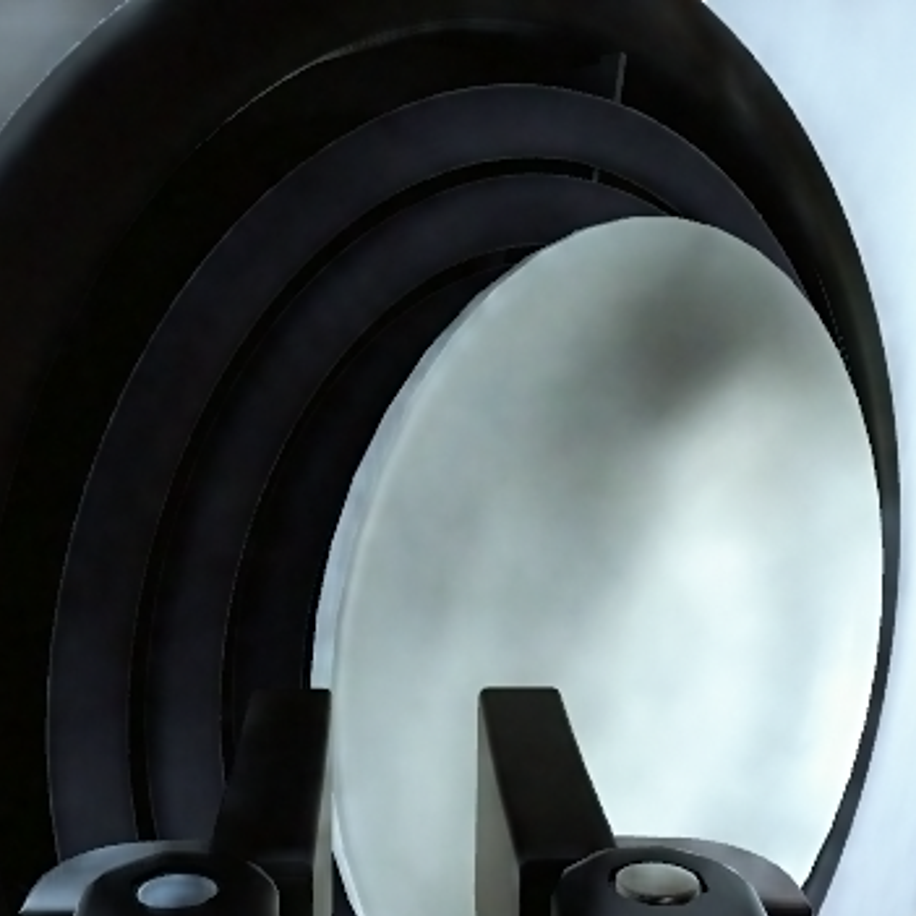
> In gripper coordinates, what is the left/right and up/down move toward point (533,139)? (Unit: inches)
right by 0.7, up by 2.2
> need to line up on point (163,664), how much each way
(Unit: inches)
left by 0.9, up by 0.1
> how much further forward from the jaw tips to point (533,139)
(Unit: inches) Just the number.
2.7
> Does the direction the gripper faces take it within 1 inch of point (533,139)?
No
